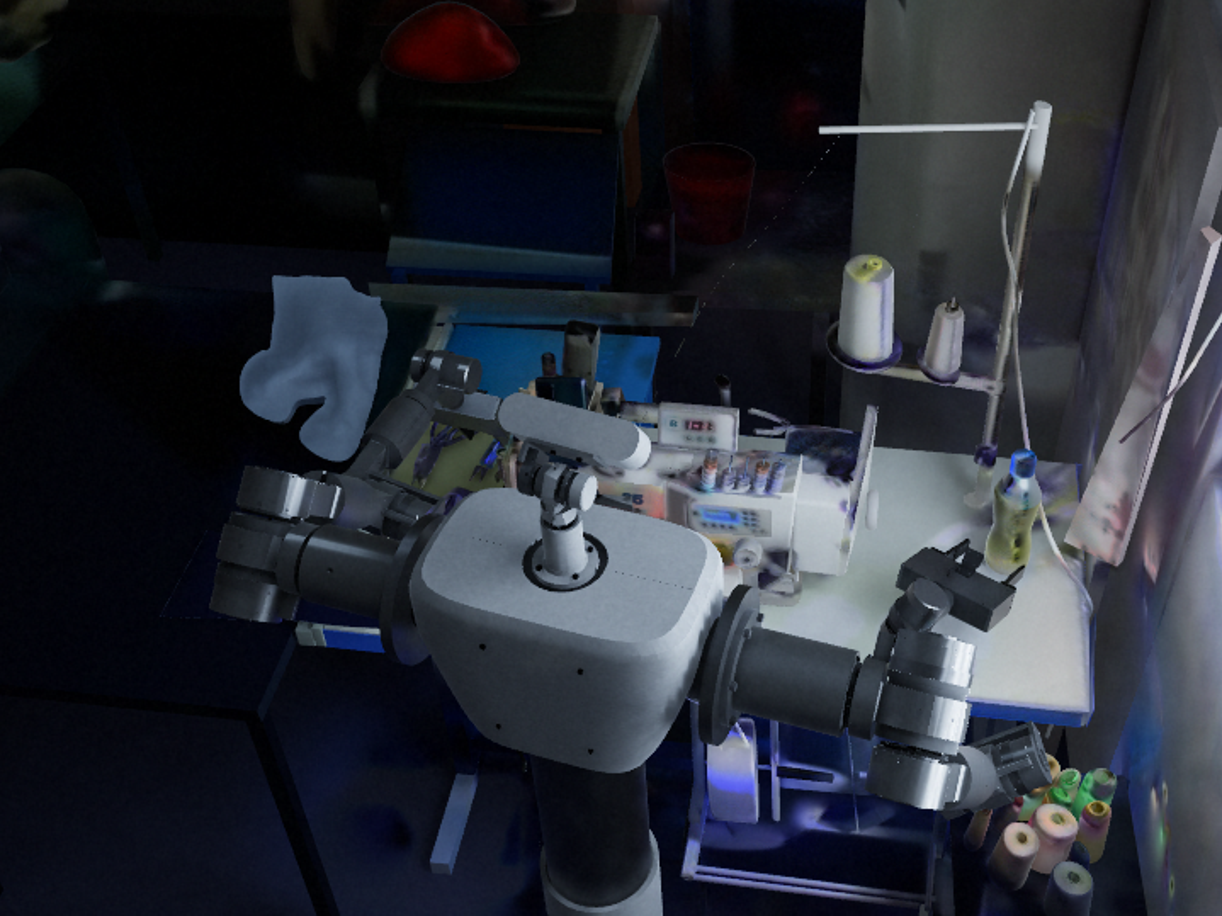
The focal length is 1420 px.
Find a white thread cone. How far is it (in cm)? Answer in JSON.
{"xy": [862, 288], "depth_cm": 230.4}
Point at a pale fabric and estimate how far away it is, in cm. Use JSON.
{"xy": [313, 332], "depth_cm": 283.9}
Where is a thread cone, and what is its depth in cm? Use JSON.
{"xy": [950, 323], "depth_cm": 231.3}
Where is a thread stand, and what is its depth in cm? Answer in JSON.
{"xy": [1022, 242], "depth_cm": 220.8}
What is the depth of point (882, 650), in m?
1.512
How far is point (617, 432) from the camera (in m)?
1.427
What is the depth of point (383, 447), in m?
2.134
